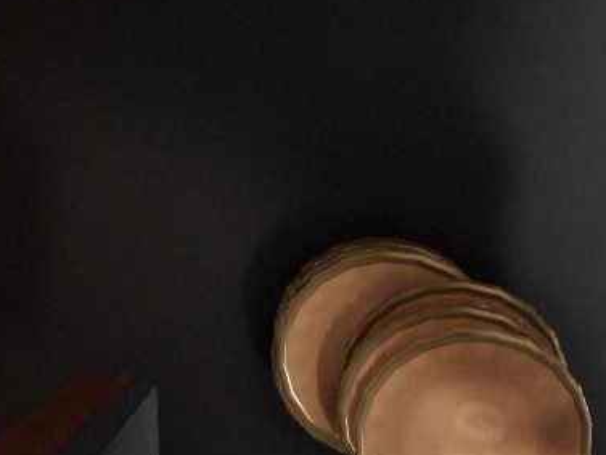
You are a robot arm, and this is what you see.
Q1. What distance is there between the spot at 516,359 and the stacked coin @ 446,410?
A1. 10 mm

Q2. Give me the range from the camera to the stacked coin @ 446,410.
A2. 133 mm

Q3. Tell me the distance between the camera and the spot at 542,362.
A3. 130 mm

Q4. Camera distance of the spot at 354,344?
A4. 138 mm

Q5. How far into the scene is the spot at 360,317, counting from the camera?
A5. 139 mm

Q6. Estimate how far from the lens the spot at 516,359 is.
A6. 130 mm

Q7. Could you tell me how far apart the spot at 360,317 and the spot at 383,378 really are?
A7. 9 mm

